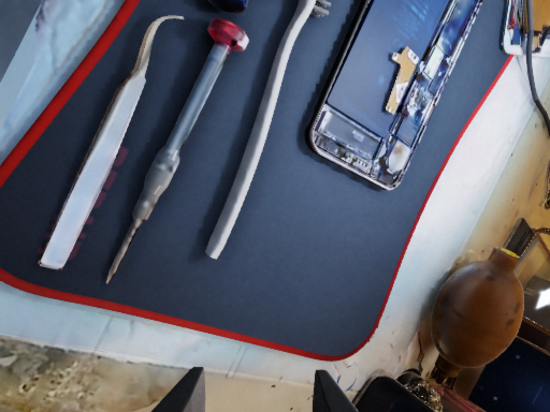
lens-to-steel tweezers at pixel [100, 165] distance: 15.3 cm
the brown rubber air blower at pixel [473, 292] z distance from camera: 26.5 cm
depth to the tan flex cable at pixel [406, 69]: 21.3 cm
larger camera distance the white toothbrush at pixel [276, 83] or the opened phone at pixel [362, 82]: The opened phone
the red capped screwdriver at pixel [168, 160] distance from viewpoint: 16.0 cm
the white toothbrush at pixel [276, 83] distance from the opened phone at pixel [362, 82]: 5.5 cm
